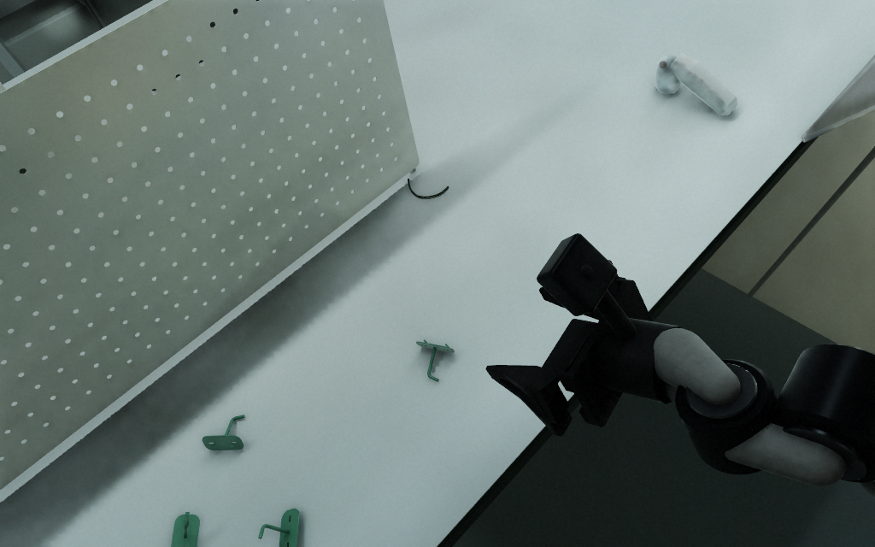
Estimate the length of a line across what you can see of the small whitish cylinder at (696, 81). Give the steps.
Physical span ≈ 11.9 cm
Edges: (656, 66), (736, 97)
Span in pixels = √((736 - 656)² + (97 - 66)²) = 86 px
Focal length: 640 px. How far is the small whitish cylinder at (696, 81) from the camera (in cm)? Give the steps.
Depth = focal length × physical span / span in pixels = 640 × 11.9 / 86 = 88.6 cm
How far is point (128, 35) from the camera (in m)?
0.546
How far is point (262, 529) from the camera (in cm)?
60.5
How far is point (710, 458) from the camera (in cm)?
40.9
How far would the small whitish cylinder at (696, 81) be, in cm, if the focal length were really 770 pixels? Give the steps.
Depth = focal length × physical span / span in pixels = 770 × 11.9 / 86 = 106.5 cm
